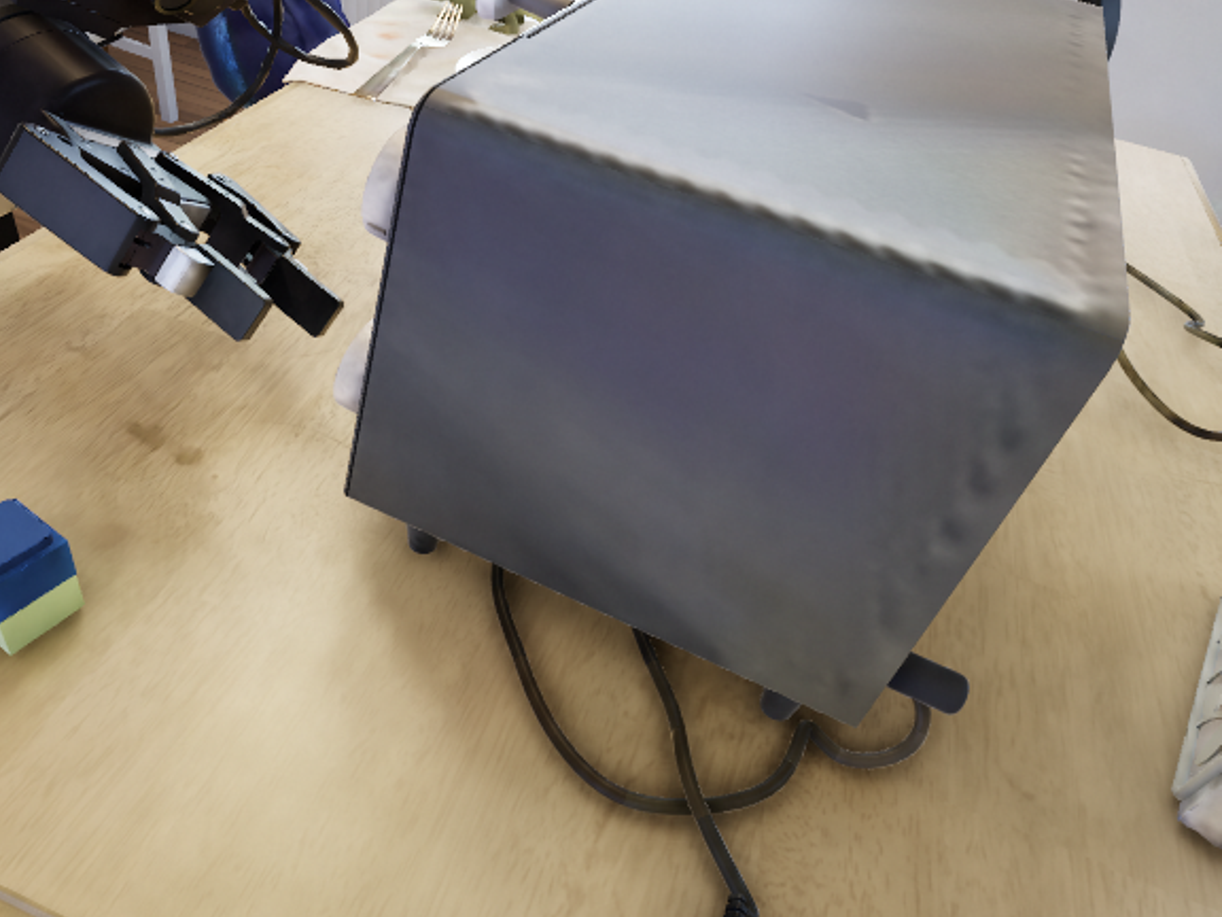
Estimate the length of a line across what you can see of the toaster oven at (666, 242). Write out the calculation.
Real span: about 20.4 cm
Edge pixels: (403, 126), (1071, 422)
Span in pixels = sqrt((1071 - 403)^2 + (422 - 126)^2) = 731 px
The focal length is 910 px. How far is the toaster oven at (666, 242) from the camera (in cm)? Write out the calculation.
Depth = focal length * real span / span in pixels = 910 * 20.4 / 731 = 25.4 cm
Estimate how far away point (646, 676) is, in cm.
37.3
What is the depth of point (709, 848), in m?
0.310
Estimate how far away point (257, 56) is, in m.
1.121
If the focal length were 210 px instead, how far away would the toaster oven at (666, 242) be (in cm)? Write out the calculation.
Depth = focal length * real span / span in pixels = 210 * 20.4 / 731 = 5.9 cm
